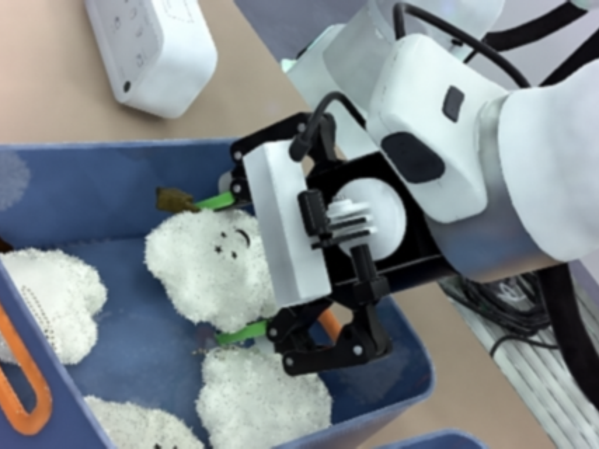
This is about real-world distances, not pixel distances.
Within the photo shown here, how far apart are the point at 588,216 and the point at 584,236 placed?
17 millimetres

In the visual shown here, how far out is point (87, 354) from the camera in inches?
27.92

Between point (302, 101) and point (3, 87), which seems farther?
point (302, 101)

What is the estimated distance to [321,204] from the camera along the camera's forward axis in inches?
23.72

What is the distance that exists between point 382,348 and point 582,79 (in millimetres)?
196

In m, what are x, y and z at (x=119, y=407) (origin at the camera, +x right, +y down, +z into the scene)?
(-0.092, 0.094, 0.665)

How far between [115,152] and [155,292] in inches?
4.22

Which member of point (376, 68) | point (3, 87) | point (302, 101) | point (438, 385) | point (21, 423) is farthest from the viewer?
point (376, 68)

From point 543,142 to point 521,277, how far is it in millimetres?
922

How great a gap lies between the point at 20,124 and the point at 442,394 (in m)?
0.36

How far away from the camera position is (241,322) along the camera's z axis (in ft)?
2.44

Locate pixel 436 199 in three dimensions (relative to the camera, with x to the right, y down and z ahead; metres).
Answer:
(0.066, -0.012, 0.619)

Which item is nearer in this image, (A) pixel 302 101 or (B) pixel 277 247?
(B) pixel 277 247

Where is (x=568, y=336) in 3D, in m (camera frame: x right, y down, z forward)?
(0.143, 0.059, 0.687)

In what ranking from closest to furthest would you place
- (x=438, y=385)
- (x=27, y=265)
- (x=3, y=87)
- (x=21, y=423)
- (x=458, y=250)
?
(x=21, y=423) → (x=458, y=250) → (x=27, y=265) → (x=3, y=87) → (x=438, y=385)

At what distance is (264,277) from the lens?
75.9 cm

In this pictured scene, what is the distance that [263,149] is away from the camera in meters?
0.60

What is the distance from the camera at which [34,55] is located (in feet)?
2.93

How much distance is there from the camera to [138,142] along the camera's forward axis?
72.7cm

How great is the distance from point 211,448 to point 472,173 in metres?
0.23

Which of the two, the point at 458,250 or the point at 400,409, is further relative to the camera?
the point at 400,409

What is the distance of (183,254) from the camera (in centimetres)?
71.9

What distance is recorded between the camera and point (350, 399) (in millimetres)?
807
